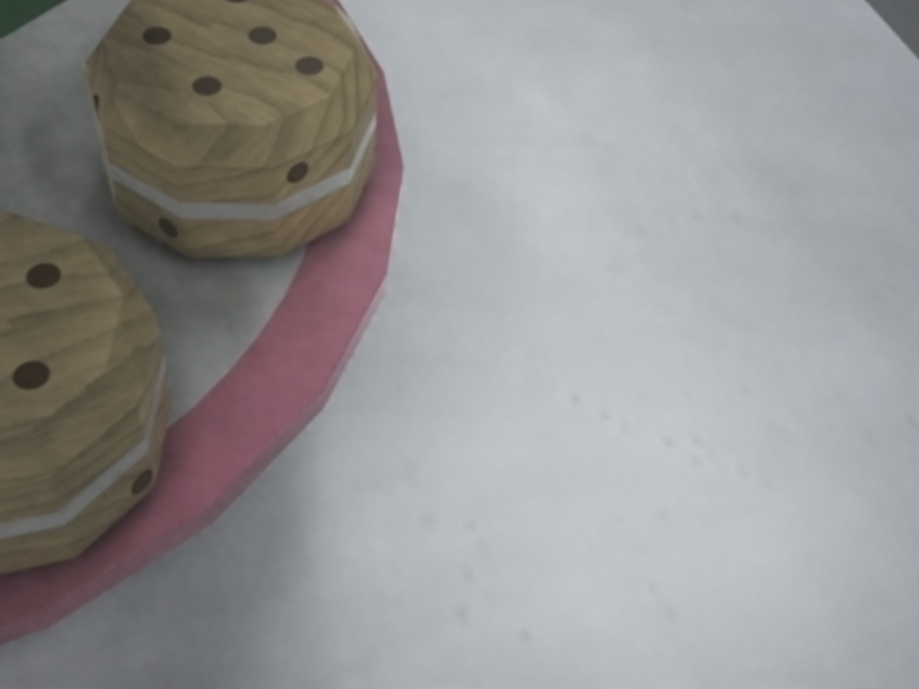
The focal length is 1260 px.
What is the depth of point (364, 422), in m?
0.297
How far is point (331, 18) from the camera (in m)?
0.232
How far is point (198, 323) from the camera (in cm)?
22.5
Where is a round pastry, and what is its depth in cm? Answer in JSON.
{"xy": [219, 161], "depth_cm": 21.4}
